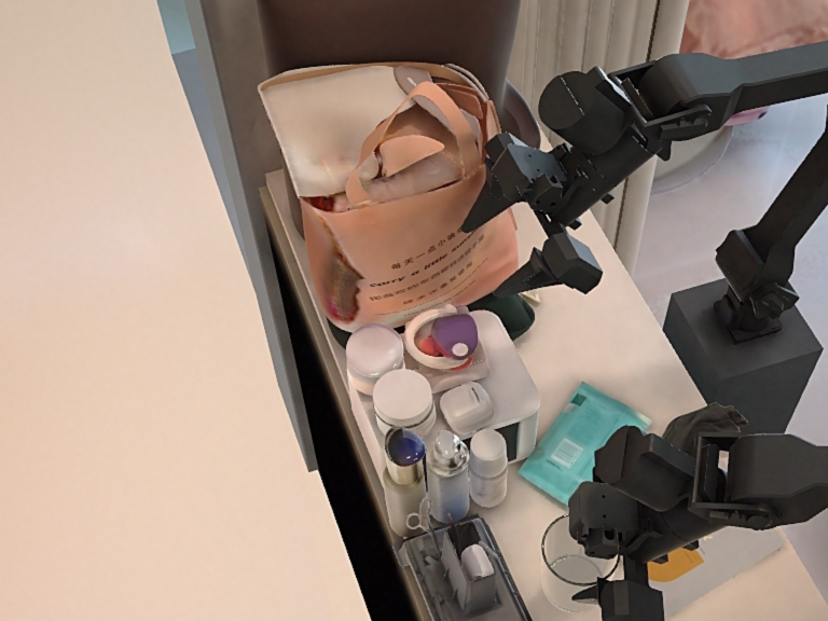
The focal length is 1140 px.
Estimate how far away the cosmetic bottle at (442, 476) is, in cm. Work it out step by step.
Real size ≈ 4.4 cm
Opposite edges: (426, 476), (467, 476)
Size in pixels = 467 − 426 = 41 px
Distance from the camera = focal length × real size ÷ size in pixels = 1140 × 4.4 ÷ 41 = 122.3 cm
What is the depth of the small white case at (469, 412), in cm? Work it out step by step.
Real size ≈ 5.2 cm
Opposite edges: (457, 387), (478, 429)
Size in pixels = √((478 − 457)² + (429 − 387)²) = 47 px
Distance from the camera = focal length × real size ÷ size in pixels = 1140 × 5.2 ÷ 47 = 126.1 cm
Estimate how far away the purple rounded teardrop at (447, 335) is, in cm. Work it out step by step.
Real size ≈ 8.2 cm
Opposite edges: (406, 349), (476, 327)
Size in pixels = √((476 − 406)² + (349 − 327)²) = 73 px
Distance from the camera = focal length × real size ÷ size in pixels = 1140 × 8.2 ÷ 73 = 128.1 cm
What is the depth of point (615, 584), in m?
1.05
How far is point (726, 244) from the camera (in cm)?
133.9
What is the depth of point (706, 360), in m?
1.42
